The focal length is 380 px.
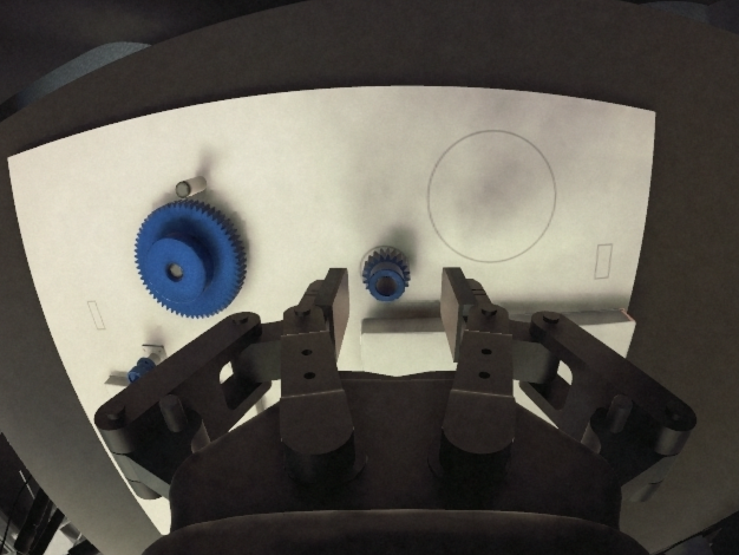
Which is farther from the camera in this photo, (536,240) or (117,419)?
(536,240)

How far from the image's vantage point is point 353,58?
153mm

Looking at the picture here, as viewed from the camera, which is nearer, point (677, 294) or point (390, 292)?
point (390, 292)

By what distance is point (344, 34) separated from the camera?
149 millimetres

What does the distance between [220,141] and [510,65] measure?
140 mm

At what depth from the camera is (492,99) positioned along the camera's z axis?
0.497ft

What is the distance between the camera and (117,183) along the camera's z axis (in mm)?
171

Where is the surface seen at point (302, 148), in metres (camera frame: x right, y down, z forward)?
(-0.030, -0.058, 0.163)

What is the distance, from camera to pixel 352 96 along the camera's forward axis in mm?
154

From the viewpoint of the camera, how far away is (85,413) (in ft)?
0.818

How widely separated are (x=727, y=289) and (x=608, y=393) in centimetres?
22.6

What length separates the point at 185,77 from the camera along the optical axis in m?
0.156

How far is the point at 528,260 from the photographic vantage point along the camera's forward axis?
17.9 cm

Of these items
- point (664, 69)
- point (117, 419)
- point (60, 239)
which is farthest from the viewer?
point (60, 239)

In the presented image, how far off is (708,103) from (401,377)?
0.233 m

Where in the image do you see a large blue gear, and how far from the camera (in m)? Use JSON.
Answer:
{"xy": [209, 255], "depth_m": 0.172}

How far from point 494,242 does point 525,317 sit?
0.147 feet

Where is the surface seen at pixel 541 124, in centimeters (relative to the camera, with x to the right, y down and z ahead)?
(7.8, -7.0, 15.4)
